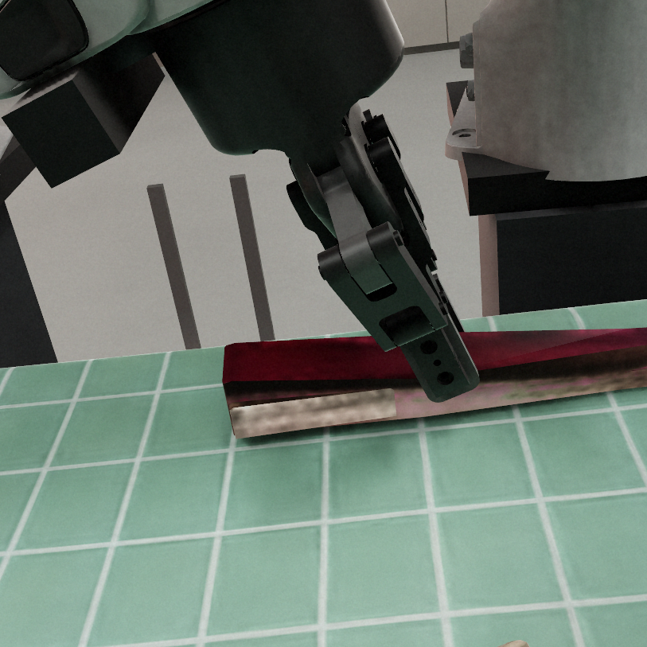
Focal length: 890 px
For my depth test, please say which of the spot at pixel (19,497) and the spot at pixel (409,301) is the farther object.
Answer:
spot at pixel (19,497)
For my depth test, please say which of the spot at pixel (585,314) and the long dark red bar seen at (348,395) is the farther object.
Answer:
spot at pixel (585,314)
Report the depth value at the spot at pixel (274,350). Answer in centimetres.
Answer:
36.7
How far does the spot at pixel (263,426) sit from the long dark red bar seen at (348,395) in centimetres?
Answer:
3.7
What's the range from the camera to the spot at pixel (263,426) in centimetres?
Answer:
35.9
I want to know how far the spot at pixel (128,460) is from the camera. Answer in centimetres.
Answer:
36.9
